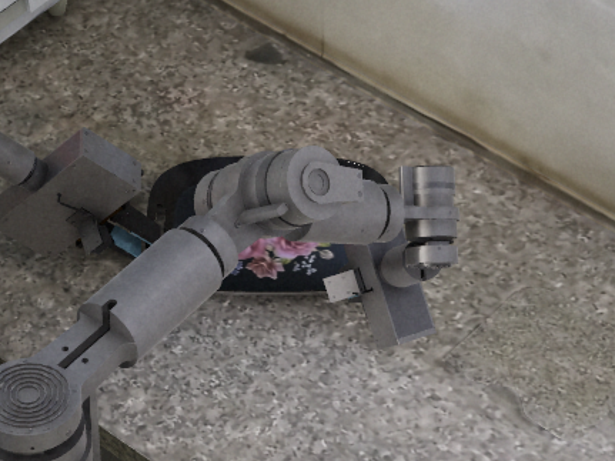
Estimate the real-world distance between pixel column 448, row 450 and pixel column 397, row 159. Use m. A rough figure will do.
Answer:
0.4
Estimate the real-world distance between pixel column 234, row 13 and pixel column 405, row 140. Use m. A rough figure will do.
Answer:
0.3
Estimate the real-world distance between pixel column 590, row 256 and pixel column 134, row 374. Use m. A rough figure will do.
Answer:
0.5
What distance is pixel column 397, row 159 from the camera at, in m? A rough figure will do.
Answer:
2.6
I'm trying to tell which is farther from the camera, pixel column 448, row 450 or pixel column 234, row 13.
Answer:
pixel column 234, row 13
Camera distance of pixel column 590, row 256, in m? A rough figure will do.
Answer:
2.5
